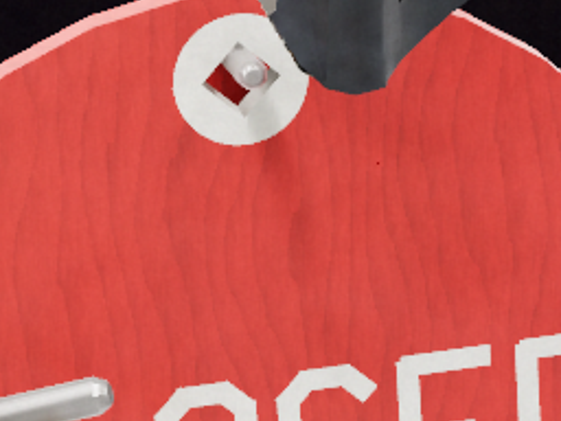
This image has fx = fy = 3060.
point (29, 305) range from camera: 542 mm
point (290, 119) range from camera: 539 mm
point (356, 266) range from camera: 551 mm
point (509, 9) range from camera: 1591 mm
